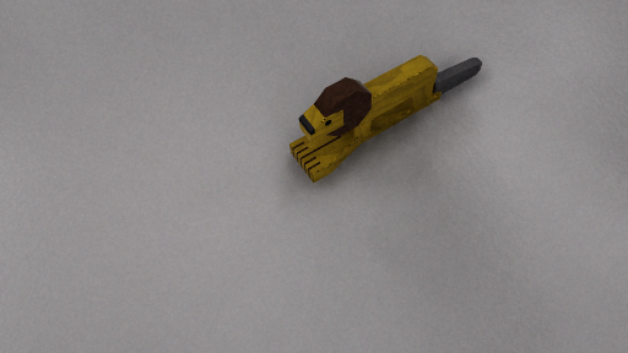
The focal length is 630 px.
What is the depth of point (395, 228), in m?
0.241
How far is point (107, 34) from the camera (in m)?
0.306
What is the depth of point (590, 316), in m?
0.218
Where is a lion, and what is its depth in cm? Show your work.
Pixel: (333, 139)
Edges: (292, 155), (430, 61)
Apparent size = sqrt((430 - 292)^2 + (155 - 61)^2) = 167 px
Real size ≈ 6.7 cm
Depth = focal length * real size / apparent size = 630 * 6.7 / 167 = 25.3 cm
